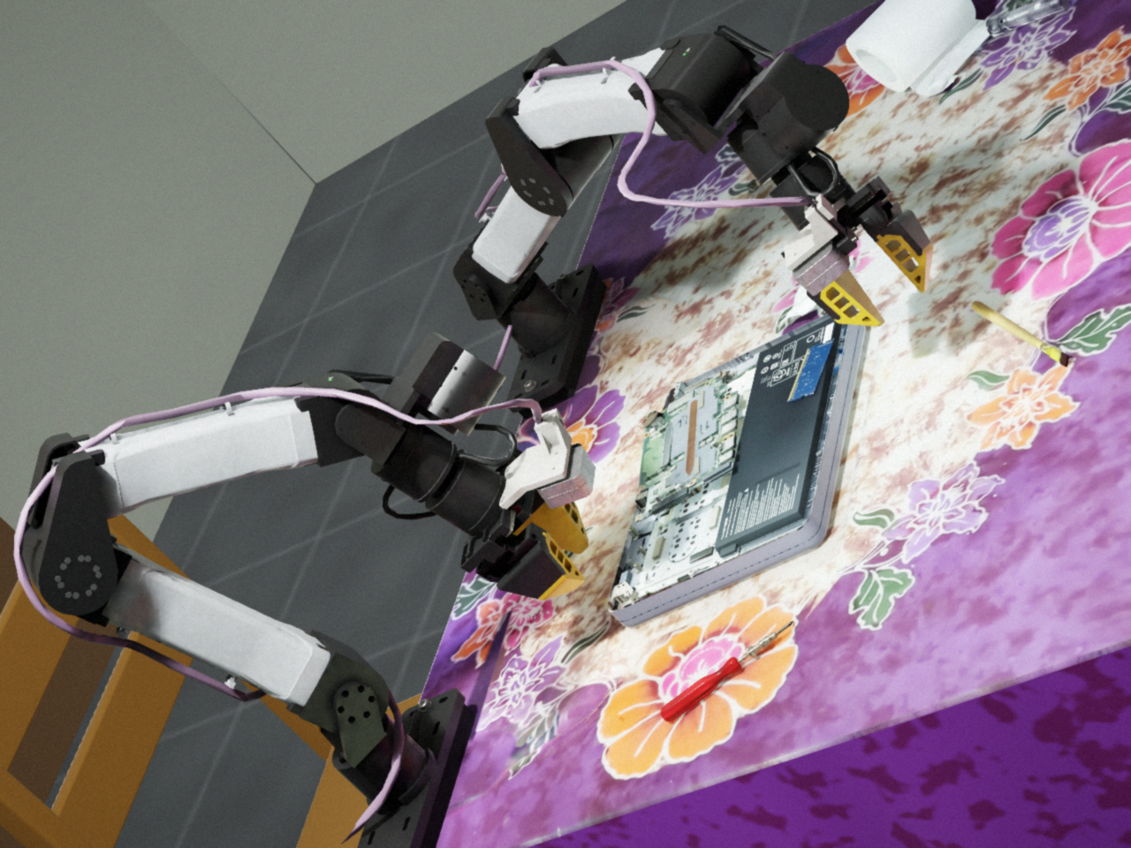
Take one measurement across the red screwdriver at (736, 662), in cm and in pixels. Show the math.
Real size: about 13.0 cm
Endpoints: (662, 717), (793, 621)
Apparent size = sqrt((793 - 662)^2 + (717 - 621)^2) = 162 px
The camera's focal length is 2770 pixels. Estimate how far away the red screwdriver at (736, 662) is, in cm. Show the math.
Distance from the camera = focal length * real size / apparent size = 2770 * 13.0 / 162 = 222.3 cm
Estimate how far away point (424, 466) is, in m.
2.27
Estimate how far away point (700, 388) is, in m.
2.51
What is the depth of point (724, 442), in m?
2.39
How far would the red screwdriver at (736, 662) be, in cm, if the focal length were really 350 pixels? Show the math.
Distance from the camera = focal length * real size / apparent size = 350 * 13.0 / 162 = 28.1 cm
